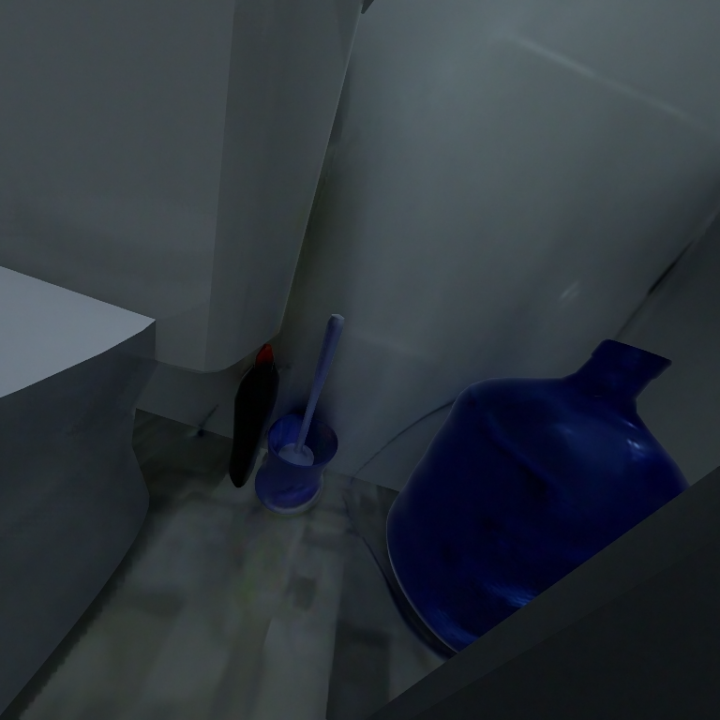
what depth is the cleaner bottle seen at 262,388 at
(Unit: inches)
15.1 inches
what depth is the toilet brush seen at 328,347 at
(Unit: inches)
13.6 inches
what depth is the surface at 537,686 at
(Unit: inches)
3.8 inches
